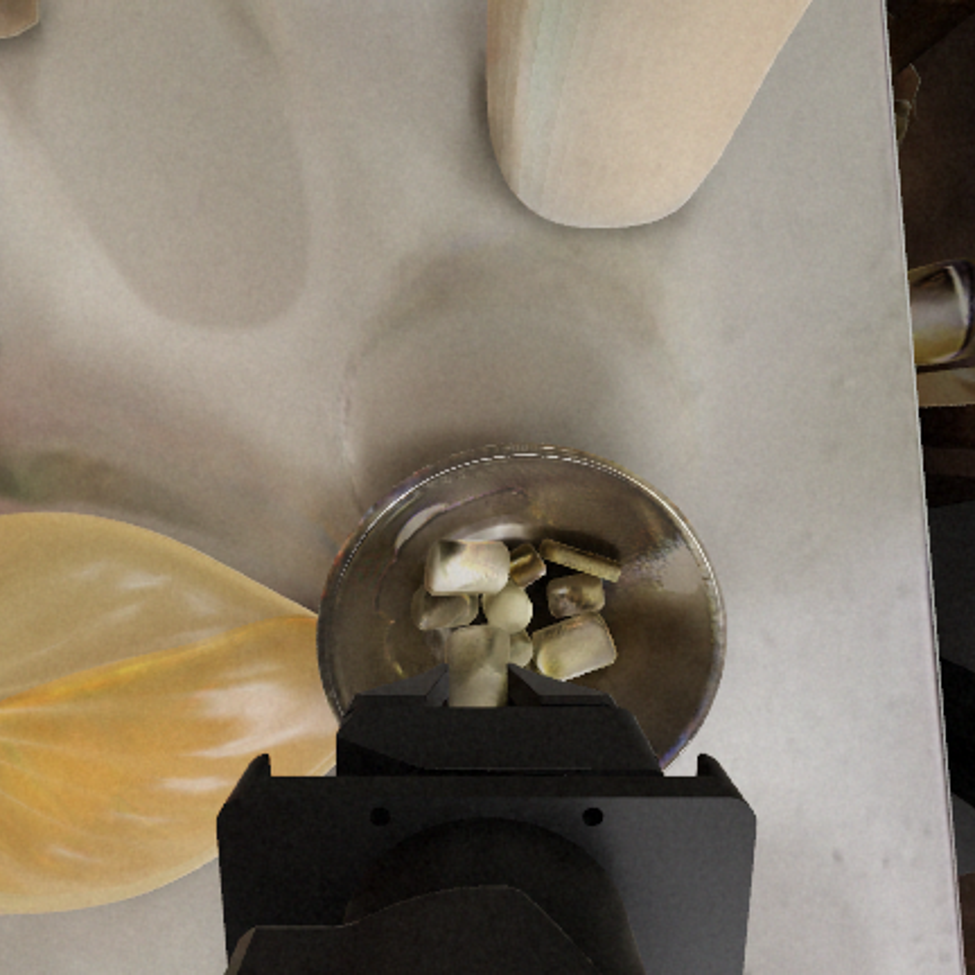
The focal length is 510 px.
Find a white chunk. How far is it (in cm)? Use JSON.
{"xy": [594, 648], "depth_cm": 20.9}
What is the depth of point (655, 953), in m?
0.101
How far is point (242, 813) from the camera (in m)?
0.096
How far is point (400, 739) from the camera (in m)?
0.115
